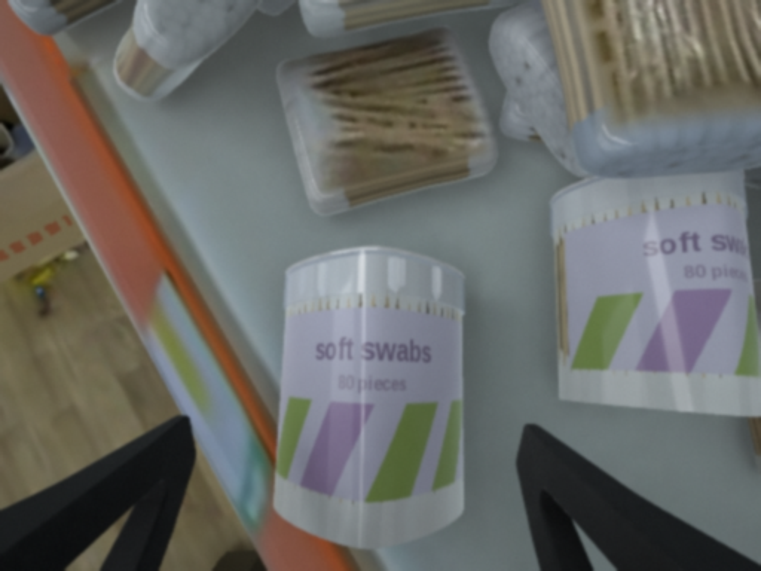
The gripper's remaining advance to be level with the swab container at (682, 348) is 17mm.
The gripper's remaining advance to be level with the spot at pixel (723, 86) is 31mm.
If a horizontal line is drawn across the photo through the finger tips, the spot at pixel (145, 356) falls above it.
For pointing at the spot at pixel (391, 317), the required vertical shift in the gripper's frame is up.
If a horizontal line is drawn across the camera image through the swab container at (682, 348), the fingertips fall below it.
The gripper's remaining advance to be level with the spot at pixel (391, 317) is 18mm.
